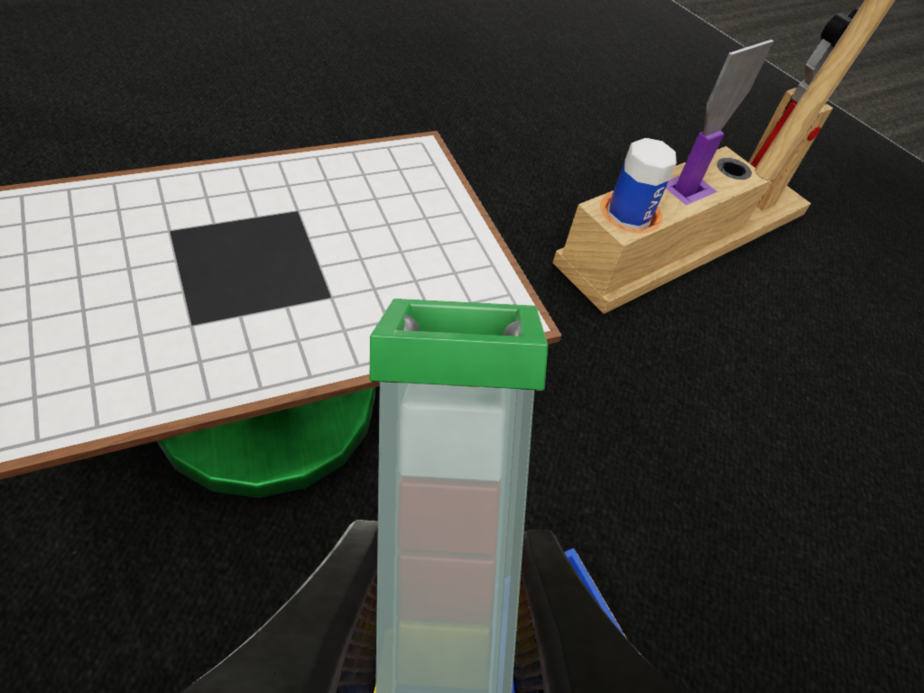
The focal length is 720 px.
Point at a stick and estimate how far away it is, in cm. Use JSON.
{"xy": [796, 126], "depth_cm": 34.5}
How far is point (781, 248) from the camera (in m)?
0.48
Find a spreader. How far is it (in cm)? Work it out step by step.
Position in the image: (745, 59)
Opposite edges: (680, 193), (752, 45)
Apparent size = sqrt((752 - 680)^2 + (193 - 45)^2) = 165 px
Physical size: about 8.9 cm
Distance = focal length * physical size / apparent size = 720 * 8.9 / 165 = 38.8 cm
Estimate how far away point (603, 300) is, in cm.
41.7
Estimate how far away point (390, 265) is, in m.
0.29
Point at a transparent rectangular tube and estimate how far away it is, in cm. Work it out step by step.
Position in the image: (449, 457)
Opposite edges: (378, 495), (526, 495)
Apparent size = 526 - 378 = 148 px
Physical size: about 2.1 cm
Distance = focal length * physical size / apparent size = 720 * 2.1 / 148 = 10.2 cm
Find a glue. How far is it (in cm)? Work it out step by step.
Position in the image: (632, 205)
Opposite edges: (619, 175), (664, 191)
Apparent size = sqrt((664 - 619)^2 + (191 - 175)^2) = 48 px
Physical size: about 2.5 cm
Distance = focal length * physical size / apparent size = 720 * 2.5 / 48 = 37.5 cm
